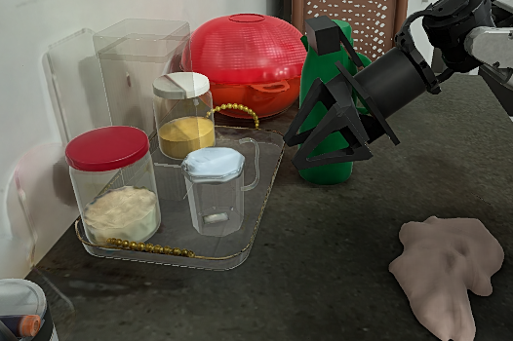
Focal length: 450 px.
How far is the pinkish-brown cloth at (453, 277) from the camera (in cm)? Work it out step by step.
Real span ≈ 12.0 cm
Edges: (397, 257), (492, 291)
Span in pixels = sqrt((492 - 397)^2 + (291 - 257)^2) = 101 px
Distance from the camera = focal length * real span / span in pixels = 450 * 12.0 / 101 = 53.5 cm
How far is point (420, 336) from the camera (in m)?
0.500
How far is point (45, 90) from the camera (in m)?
0.594
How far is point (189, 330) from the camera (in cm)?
50.2
